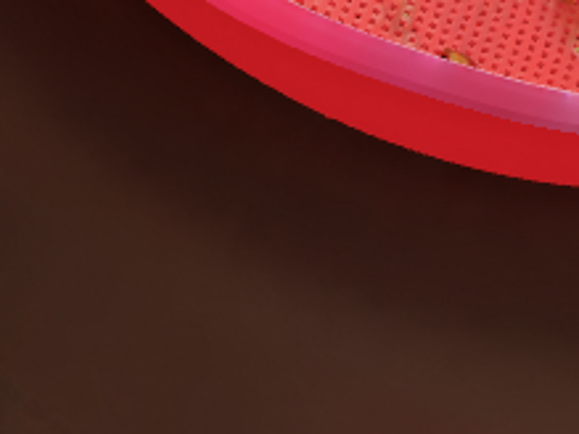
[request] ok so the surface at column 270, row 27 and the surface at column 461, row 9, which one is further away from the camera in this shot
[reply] the surface at column 461, row 9
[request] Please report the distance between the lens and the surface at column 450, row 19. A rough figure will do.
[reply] ~31 inches
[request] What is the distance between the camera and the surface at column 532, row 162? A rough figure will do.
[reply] ~29 inches
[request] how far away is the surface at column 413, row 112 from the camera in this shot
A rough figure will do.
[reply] ~28 inches
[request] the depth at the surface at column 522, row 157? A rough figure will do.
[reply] ~29 inches
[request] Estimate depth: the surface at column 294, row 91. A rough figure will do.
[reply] ~28 inches
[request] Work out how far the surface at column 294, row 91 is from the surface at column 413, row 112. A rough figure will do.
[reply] ~2 inches
